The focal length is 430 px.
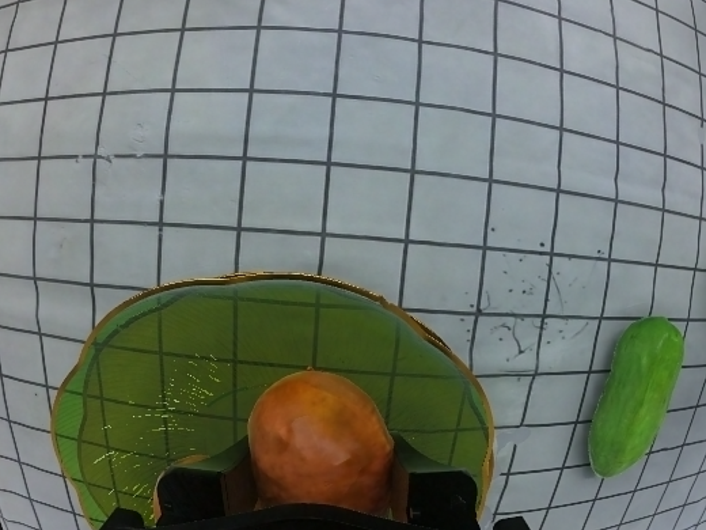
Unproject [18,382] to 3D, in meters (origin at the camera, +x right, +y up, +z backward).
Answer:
(-0.243, -0.086, -0.235)

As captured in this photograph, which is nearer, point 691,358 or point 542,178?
point 542,178

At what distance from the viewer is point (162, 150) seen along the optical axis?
8.73 inches

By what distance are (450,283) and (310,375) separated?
0.109 metres

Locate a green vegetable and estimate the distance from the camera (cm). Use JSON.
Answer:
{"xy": [659, 354], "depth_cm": 21.7}

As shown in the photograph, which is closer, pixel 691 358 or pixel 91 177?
pixel 91 177

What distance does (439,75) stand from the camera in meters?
0.227

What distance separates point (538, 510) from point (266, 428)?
25.0 cm

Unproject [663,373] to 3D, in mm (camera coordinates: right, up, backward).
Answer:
(200, -69, -218)

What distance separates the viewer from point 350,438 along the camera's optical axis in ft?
0.505

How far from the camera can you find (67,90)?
0.697ft

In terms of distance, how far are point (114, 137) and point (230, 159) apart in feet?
0.247

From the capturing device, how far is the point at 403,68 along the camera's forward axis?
0.225 m

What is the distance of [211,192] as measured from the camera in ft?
0.750

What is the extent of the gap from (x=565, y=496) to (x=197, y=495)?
0.289 m

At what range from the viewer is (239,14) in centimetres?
21.5

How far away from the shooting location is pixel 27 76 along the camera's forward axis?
0.208 m

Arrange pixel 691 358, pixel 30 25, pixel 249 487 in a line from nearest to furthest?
pixel 249 487 → pixel 30 25 → pixel 691 358
